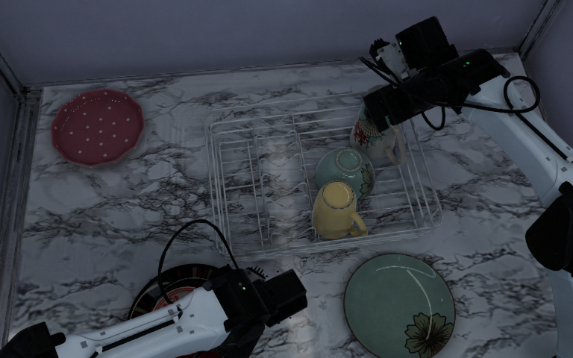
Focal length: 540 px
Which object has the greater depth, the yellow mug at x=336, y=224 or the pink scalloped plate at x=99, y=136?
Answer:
the pink scalloped plate
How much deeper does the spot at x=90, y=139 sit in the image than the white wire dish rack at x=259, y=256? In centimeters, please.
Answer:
approximately 17.3 centimetres
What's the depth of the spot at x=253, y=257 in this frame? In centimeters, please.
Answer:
approximately 94.5 centimetres
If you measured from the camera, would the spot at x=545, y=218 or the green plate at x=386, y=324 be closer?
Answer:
the spot at x=545, y=218
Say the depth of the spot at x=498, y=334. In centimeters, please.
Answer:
approximately 96.7 centimetres
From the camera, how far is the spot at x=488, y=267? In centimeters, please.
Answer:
approximately 102.7 centimetres
